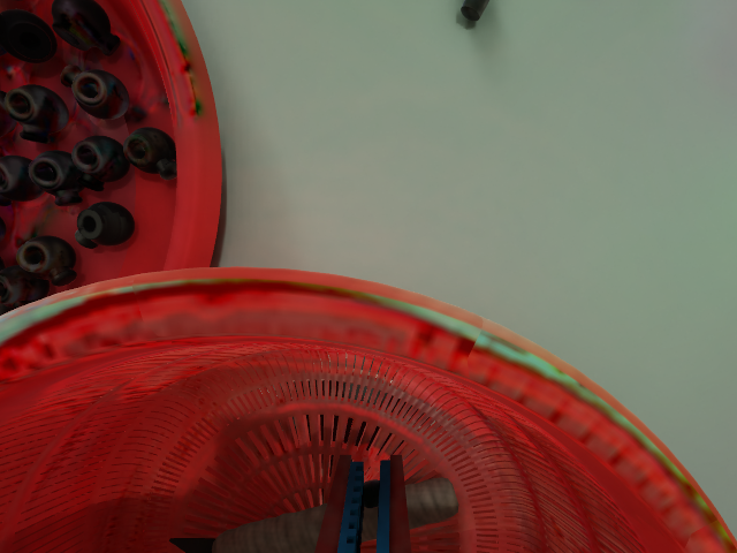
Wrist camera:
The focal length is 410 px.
The camera is separated from the point at (720, 540) by 8.0cm.
Taking depth into account, the point at (83, 519) and the point at (384, 328) are 16.4cm apart.
The point at (384, 328) has a depth from the camera of 7.7cm.
The camera is separated from the point at (118, 112) by 15.4cm.
The actual distance between the point at (184, 108) and the point at (720, 540) is close to 17.7cm.
Measured point to point, the point at (129, 258) and the point at (99, 514) are 10.2cm apart.
In camera coordinates, the point at (83, 519) has a depth of 16.4cm.
In the depth comparison of the point at (184, 108) and the point at (129, 258), the closer one is the point at (184, 108).
